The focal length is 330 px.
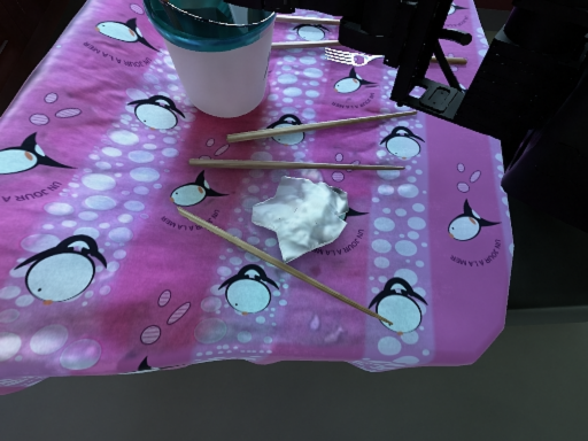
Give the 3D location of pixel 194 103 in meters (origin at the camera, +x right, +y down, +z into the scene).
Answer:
(-0.117, -0.137, 0.388)

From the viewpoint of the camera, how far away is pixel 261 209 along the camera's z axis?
1.092ft

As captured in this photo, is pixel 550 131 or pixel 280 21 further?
pixel 280 21

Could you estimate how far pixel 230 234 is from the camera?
321mm

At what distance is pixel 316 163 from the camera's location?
0.369m

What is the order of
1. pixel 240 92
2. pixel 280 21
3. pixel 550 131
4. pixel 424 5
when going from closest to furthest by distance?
pixel 550 131 → pixel 424 5 → pixel 240 92 → pixel 280 21

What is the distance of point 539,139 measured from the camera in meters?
0.173

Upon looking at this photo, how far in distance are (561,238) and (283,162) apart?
0.571m

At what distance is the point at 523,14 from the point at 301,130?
239 millimetres

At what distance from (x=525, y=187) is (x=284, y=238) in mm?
193

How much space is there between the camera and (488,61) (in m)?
0.206

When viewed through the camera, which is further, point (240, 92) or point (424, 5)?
point (240, 92)

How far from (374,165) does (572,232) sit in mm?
502

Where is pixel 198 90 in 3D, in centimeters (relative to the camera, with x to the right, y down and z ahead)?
(-10.3, -13.9, 35.4)

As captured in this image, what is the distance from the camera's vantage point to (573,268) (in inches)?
23.07

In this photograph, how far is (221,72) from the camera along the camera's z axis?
1.065 ft

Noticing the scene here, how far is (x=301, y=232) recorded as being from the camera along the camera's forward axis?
0.314 meters
